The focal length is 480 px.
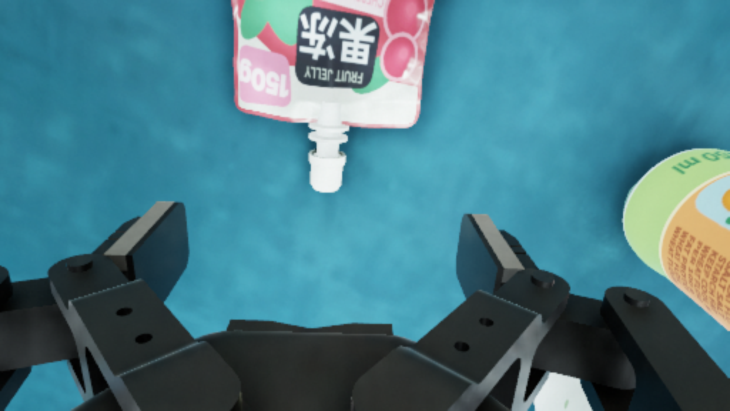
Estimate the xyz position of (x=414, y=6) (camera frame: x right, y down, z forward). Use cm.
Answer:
(2.0, -8.0, 19.2)

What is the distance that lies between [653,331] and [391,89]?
146 millimetres

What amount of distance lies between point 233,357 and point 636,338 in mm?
74

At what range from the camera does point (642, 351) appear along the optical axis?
86 mm

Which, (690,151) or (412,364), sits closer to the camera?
(412,364)

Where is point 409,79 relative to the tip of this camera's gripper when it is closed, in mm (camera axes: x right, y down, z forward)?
(32, -62, 53)

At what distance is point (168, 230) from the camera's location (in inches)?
5.24

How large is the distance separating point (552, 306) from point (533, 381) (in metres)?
0.02

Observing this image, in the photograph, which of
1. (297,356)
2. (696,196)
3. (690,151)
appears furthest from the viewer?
(690,151)

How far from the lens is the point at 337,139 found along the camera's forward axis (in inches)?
8.31

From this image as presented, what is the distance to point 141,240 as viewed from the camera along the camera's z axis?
0.12 meters

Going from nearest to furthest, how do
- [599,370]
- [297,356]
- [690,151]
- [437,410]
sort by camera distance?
1. [437,410]
2. [297,356]
3. [599,370]
4. [690,151]

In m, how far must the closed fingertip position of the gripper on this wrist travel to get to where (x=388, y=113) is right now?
0.08

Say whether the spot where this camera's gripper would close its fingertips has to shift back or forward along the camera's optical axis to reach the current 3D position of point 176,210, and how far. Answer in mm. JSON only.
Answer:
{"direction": "back", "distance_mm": 18}

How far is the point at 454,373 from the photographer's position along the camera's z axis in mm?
69

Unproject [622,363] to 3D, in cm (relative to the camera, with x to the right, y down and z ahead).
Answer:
(5.5, 3.4, 10.2)

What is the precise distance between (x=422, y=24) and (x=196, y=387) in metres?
0.17

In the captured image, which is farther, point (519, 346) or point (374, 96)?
point (374, 96)

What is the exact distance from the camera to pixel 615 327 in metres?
0.10

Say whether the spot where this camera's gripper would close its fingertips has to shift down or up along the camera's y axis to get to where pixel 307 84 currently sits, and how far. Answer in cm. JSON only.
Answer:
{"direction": "up", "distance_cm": 5.9}

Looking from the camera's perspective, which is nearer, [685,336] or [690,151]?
[685,336]

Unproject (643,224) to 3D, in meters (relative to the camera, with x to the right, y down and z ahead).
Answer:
(0.127, 0.009, 0.219)

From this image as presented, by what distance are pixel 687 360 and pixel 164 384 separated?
0.09 metres

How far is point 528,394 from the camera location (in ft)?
0.34

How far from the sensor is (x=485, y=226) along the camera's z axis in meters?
0.14

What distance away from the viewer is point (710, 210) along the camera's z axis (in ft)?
0.61
